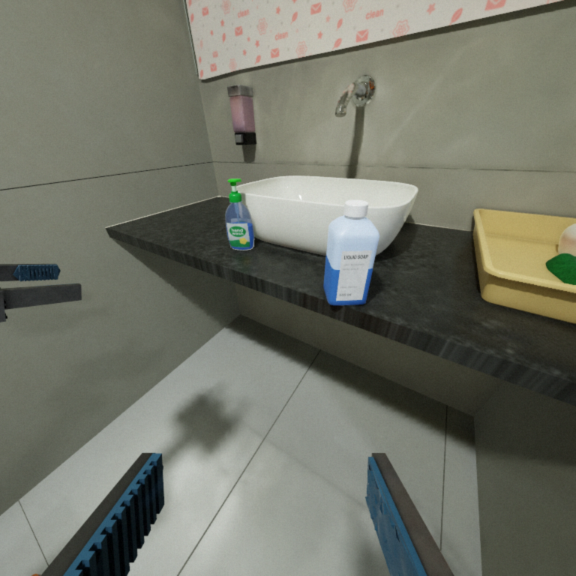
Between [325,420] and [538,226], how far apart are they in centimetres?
95.0

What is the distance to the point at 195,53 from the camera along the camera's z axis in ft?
2.74

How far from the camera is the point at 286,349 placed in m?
1.29

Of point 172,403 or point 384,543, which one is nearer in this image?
point 384,543

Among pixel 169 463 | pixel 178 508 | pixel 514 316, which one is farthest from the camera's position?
pixel 169 463

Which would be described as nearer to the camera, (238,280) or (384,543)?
(384,543)

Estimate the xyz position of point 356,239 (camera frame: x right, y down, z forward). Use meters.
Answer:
(0.097, -0.068, 0.321)

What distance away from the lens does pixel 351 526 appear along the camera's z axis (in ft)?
2.32

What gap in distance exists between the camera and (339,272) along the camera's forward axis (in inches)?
13.80

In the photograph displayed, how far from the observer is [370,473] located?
95mm

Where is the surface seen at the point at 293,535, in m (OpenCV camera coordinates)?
(0.017, 0.755, 0.693)

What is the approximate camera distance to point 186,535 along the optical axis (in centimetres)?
69.8

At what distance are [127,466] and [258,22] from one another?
5.128ft

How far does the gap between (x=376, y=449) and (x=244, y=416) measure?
0.55m

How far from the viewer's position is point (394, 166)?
0.69 m

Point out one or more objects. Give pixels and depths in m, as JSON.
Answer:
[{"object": "white cap", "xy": [354, 205], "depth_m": 0.313}, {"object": "liquid soap container", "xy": [345, 232], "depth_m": 0.319}, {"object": "clear soap bottle", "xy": [241, 232], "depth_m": 0.556}, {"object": "chrome wall tap", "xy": [359, 95], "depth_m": 0.617}, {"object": "beige plastic tray", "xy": [523, 274], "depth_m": 0.458}, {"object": "wall soap dispenser", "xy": [245, 109], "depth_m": 0.796}]

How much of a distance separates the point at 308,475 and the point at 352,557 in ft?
0.73

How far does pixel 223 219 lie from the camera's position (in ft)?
2.67
